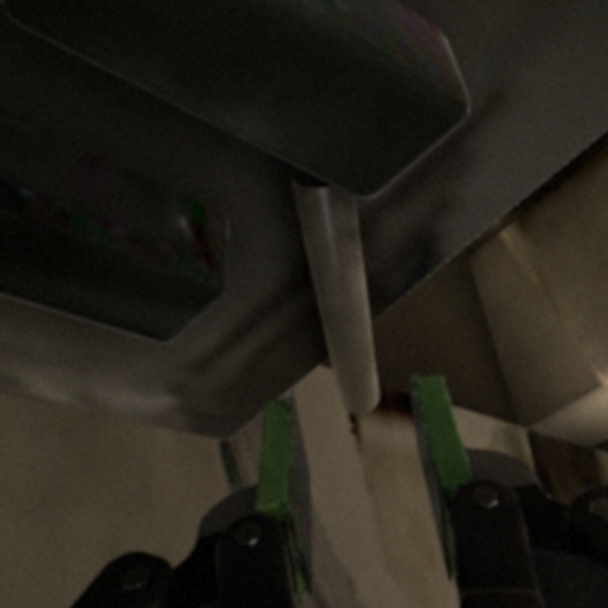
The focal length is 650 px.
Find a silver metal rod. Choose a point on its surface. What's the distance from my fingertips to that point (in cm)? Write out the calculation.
Where the fingertips would meet: at (357, 422), depth ≈ 16.0 cm
Silver metal rod: at (335, 280), depth ≈ 16.8 cm
Ahead = object depth - fingertip depth = 16.8 - 16.0 = 0.8 cm
Right of the fingertips ≈ -0.5 cm
Down from the fingertips ≈ -3.4 cm
Distance = √(ahead² + right² + down²) = √(0.8² + (-0.5)² + (-3.4)²) = 3.5 cm
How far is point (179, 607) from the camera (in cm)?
10.8
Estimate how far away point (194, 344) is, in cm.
20.8
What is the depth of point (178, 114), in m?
0.143
